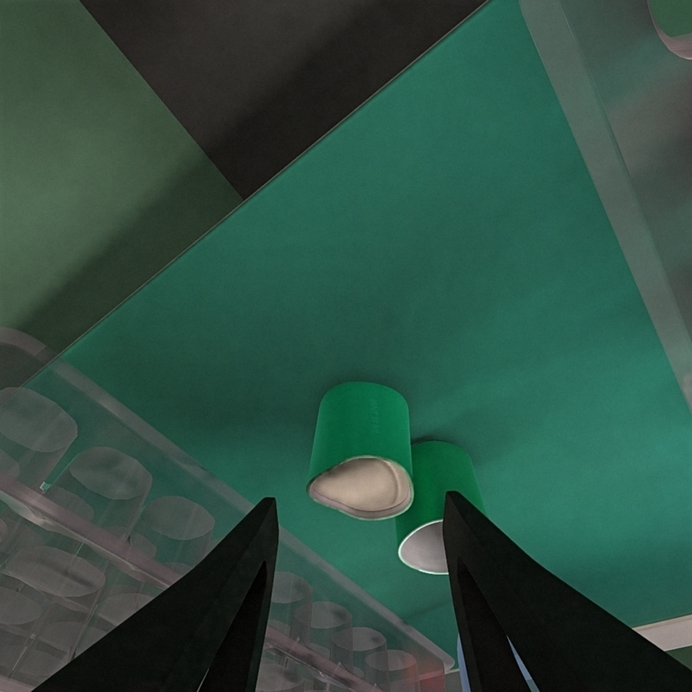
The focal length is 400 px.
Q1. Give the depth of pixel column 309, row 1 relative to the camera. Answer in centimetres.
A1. About 65.6 cm

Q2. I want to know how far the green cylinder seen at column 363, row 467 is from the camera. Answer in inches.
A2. About 4.4 in

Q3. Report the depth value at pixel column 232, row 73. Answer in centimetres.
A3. About 71.2 cm

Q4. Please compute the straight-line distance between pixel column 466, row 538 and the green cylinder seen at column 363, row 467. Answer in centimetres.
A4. About 3.5 cm

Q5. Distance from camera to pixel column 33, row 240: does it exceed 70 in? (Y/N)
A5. N

